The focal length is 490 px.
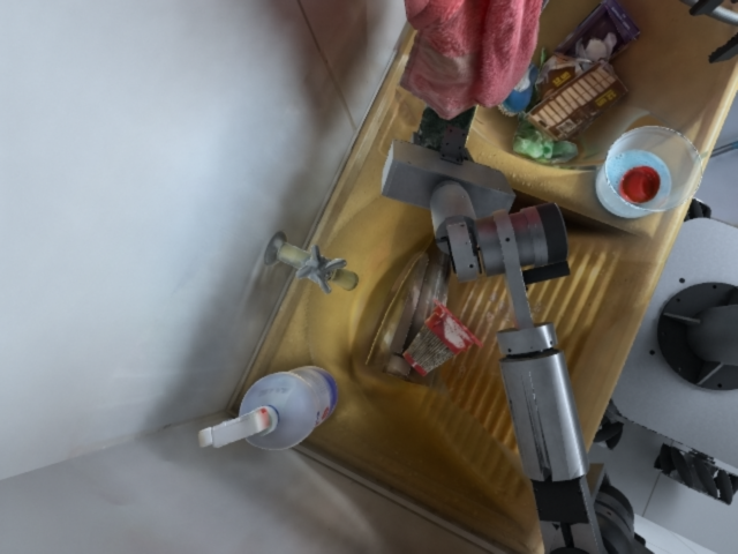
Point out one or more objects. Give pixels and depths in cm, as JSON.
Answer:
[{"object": "red bottle cap", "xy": [639, 181], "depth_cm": 67.9}, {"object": "open purple box", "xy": [592, 24], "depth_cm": 88.2}, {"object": "white bottle", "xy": [299, 388], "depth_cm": 54.8}, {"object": "green plastic bag", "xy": [543, 144], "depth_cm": 83.5}]

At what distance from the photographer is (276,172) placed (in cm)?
54.5

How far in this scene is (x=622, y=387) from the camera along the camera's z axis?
3.811ft

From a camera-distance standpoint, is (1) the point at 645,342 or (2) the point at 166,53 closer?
(2) the point at 166,53

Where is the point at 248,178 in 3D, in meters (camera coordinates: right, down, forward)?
(-0.122, -0.100, 0.494)

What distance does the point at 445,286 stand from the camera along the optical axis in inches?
32.33

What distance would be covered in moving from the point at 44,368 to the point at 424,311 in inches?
22.17

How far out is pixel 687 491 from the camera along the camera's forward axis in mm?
1396

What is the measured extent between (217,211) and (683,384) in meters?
1.15

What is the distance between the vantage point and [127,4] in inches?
11.22

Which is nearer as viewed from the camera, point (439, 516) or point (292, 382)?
point (292, 382)

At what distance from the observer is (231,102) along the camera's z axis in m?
0.42

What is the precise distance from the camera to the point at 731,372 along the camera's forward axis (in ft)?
3.68

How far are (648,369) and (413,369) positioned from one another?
2.282 feet

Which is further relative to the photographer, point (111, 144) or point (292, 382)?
point (292, 382)

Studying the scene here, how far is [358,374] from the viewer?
82.4 cm

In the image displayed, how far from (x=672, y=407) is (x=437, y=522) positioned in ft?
2.60

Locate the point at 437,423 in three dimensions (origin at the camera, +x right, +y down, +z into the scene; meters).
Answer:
(0.111, 0.237, 0.795)
